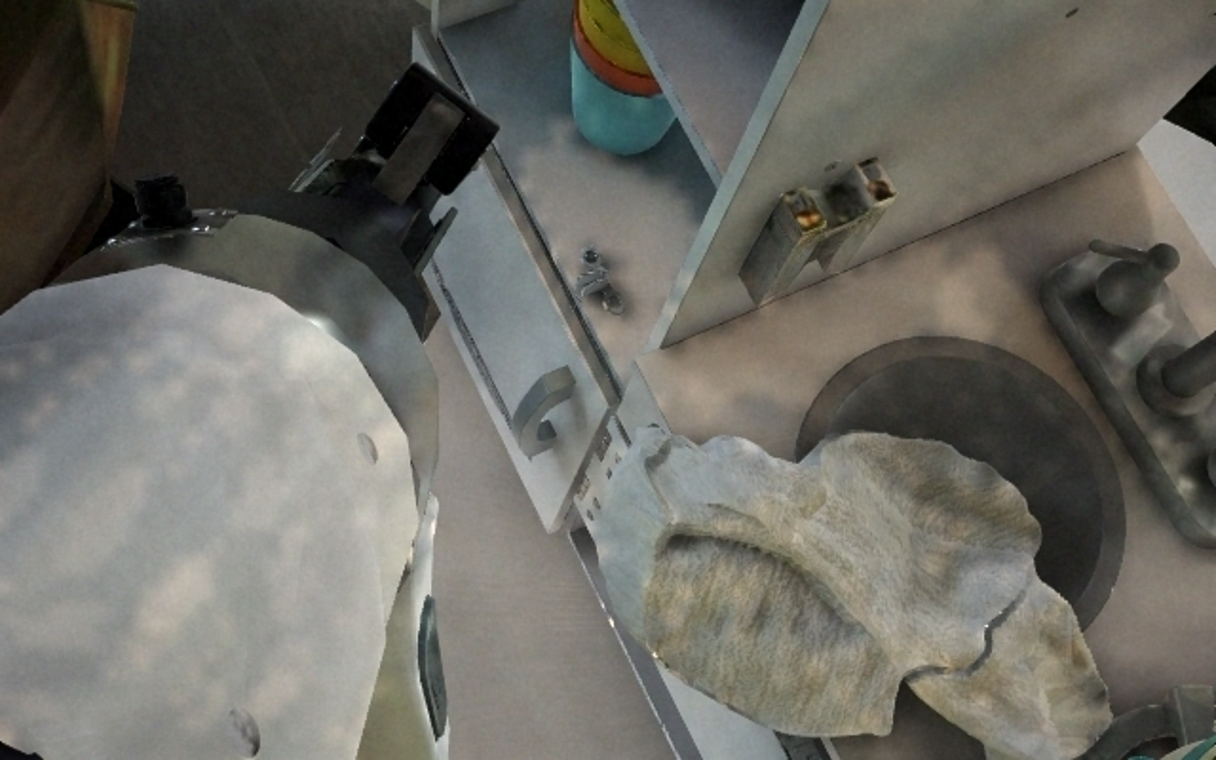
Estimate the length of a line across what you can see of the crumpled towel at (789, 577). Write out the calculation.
Actual span: about 21.5 cm
Edges: (598, 554), (1073, 612)
Apparent span = sqrt((1073 - 598)^2 + (612 - 554)^2) = 479 px
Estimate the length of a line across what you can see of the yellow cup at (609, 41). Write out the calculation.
Actual span: about 4.4 cm
Edges: (579, 13), (644, 73)
Apparent span = sqrt((644 - 579)^2 + (73 - 13)^2) = 88 px
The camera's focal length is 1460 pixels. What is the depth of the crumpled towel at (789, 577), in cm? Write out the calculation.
Distance = focal length * actual span / apparent span = 1460 * 21.5 / 479 = 65.5 cm
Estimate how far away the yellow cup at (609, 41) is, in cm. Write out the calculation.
Distance = focal length * actual span / apparent span = 1460 * 4.4 / 88 = 73.0 cm
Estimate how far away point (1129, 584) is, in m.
0.686
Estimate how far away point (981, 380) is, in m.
0.725
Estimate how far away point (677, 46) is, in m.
0.565
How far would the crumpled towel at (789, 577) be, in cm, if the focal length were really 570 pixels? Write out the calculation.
Distance = focal length * actual span / apparent span = 570 * 21.5 / 479 = 25.6 cm
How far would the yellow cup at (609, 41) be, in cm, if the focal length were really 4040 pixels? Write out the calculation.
Distance = focal length * actual span / apparent span = 4040 * 4.4 / 88 = 202.0 cm
